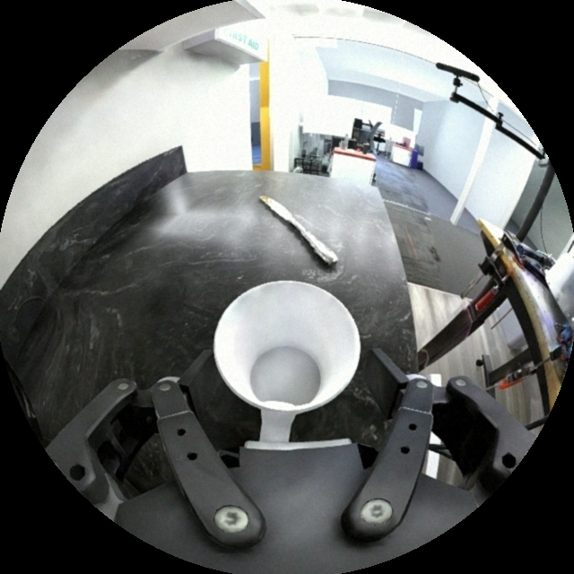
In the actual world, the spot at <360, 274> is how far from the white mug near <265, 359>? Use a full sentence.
In the real scene, the spot at <360, 274> and the white mug near <265, 359> are separated by 15.6 cm, point to point.
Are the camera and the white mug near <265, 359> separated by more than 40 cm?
No.
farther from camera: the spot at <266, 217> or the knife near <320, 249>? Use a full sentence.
Of the spot at <266, 217> and the knife near <320, 249>, the more distant from the viewpoint is the spot at <266, 217>.
